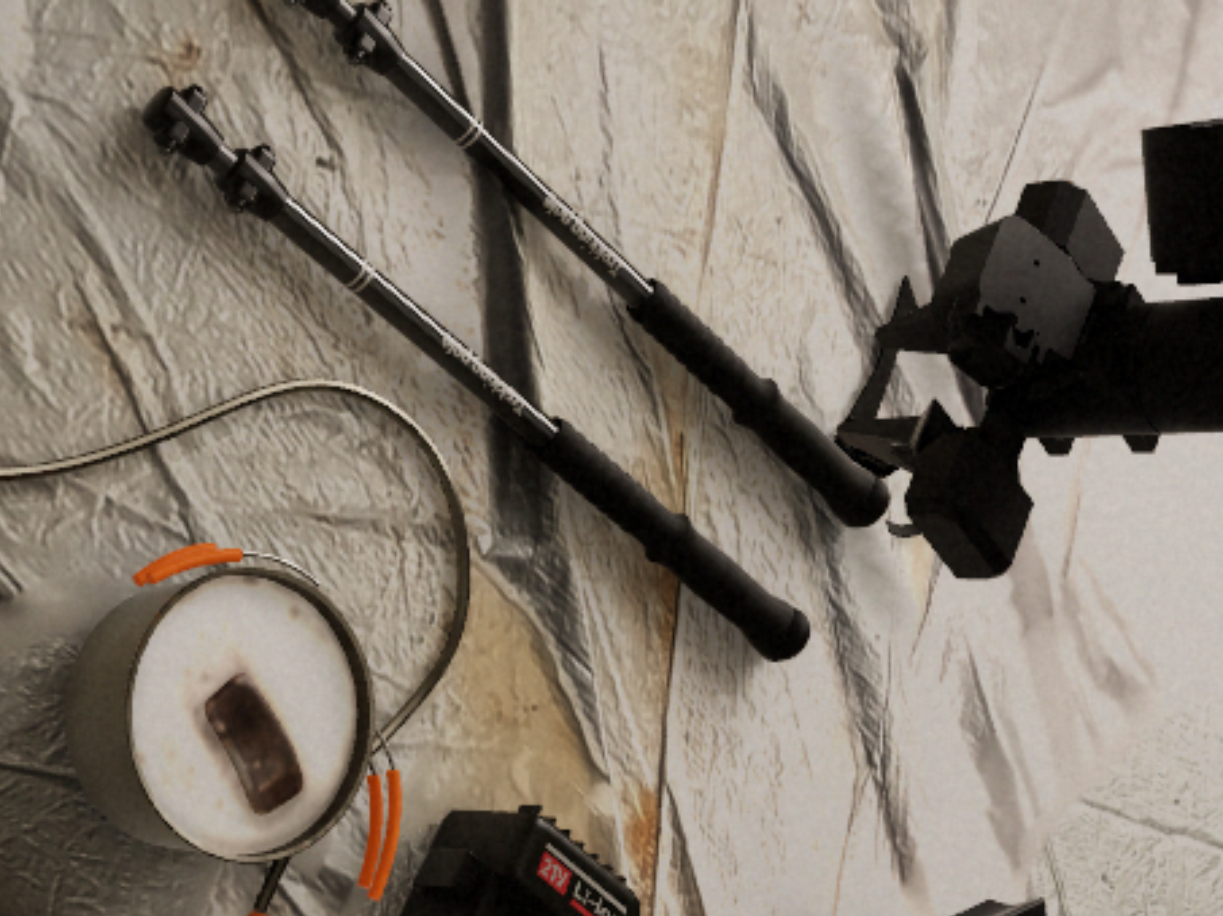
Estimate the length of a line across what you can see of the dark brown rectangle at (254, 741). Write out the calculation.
Actual span ≈ 5.8 cm
Endpoints: (226, 682), (284, 802)
Apparent span = √((284 - 226)² + (802 - 682)²) = 133 px
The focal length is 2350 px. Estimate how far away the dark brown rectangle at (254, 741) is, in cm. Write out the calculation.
Distance from the camera = focal length · actual span / apparent span = 2350 · 5.8 / 133 = 102.5 cm
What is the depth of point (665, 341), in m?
1.224
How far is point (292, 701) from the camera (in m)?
1.021
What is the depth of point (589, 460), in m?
1.175
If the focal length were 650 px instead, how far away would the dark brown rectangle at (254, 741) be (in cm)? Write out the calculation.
Distance from the camera = focal length · actual span / apparent span = 650 · 5.8 / 133 = 28.3 cm
